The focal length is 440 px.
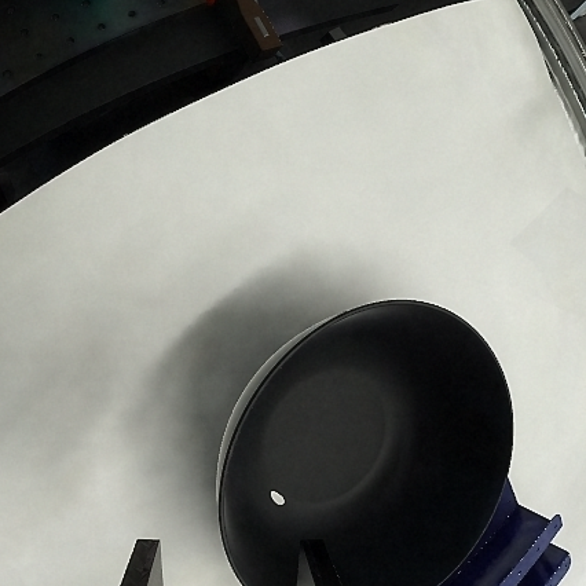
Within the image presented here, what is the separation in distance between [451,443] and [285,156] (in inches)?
7.78

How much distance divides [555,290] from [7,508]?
0.433m

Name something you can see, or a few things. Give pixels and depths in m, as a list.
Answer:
- black bowl [433, 450]: 0.264 m

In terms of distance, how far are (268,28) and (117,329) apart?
23.8 centimetres

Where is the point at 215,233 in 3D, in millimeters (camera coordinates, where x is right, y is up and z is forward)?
(-38, 30, 216)

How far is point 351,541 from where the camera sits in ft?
0.803

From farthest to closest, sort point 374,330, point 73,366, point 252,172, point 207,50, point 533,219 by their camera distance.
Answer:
point 533,219 → point 207,50 → point 374,330 → point 252,172 → point 73,366

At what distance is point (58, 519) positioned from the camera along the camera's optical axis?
0.175 m

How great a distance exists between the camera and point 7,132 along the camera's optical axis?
9.71 inches

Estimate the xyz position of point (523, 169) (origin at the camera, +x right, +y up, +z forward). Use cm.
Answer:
(20.1, 10.4, 33.9)

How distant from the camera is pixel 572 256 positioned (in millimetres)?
375

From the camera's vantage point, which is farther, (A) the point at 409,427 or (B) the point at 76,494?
(A) the point at 409,427

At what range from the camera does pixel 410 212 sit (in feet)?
0.924

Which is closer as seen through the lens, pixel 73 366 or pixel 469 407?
pixel 73 366

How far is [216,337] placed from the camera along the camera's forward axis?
0.744 ft

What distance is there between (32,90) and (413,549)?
1.293 feet

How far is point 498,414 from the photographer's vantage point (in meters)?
0.232

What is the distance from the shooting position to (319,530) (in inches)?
9.66
